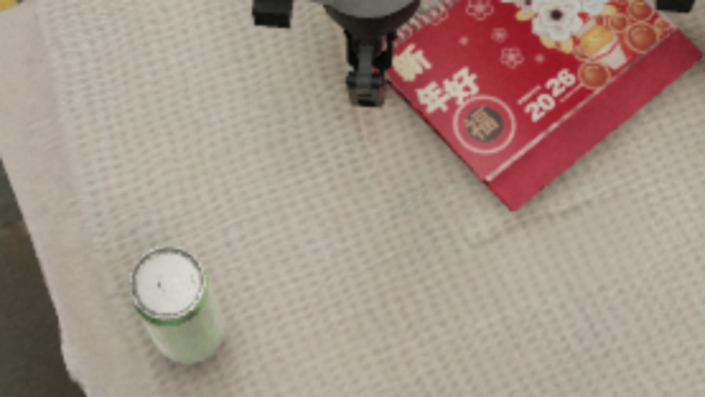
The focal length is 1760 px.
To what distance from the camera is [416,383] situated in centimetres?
135.6

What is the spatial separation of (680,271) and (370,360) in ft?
0.83

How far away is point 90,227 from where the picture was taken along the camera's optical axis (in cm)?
139.8

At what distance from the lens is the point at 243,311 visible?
4.512ft

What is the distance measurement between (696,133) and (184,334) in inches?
17.60

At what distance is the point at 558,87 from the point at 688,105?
108mm

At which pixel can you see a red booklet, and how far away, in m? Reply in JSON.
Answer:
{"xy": [581, 21], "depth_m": 1.425}

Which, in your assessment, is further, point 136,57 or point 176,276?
point 136,57

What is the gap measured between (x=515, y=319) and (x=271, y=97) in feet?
0.88

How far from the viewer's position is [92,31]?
144.8 centimetres

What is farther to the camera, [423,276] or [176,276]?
[423,276]

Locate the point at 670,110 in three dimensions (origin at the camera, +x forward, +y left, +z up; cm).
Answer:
(141.6, -25.8, 7.1)

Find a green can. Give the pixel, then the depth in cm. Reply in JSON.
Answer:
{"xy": [169, 296], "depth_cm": 123.1}

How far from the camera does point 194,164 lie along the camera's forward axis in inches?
55.59

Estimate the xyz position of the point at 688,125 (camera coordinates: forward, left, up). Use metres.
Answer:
(1.412, -0.271, 0.058)

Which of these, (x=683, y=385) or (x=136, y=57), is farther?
(x=136, y=57)

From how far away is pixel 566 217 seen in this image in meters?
1.39

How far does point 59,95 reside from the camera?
1.43m

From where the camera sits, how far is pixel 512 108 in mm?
1401
